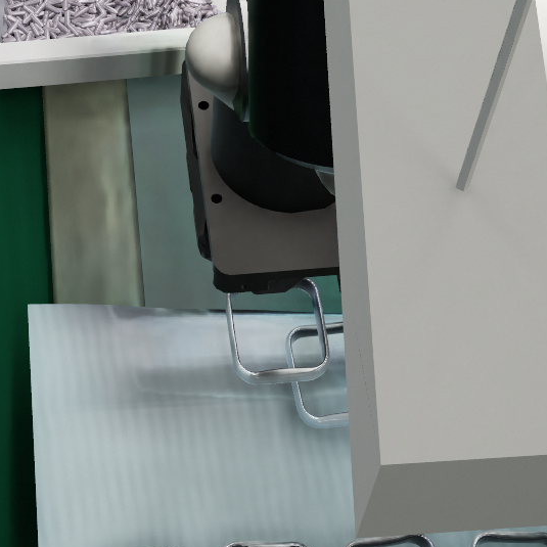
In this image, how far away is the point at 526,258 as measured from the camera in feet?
0.99

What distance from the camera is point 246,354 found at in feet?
2.51

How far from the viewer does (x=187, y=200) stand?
83.3 centimetres

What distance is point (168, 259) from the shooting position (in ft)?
2.68

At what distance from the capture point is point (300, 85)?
47.1 centimetres

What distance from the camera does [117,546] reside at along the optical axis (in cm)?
71.1

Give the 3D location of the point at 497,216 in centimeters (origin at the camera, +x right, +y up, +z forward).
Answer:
(3.7, 1.0, 30.4)

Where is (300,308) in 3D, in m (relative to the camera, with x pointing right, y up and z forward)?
(0.012, -0.015, 0.811)

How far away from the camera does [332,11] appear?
1.137 feet

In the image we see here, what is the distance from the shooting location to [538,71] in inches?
12.58

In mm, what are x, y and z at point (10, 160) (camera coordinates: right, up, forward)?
(-124, 53, 850)

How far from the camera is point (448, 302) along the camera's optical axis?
29.5cm
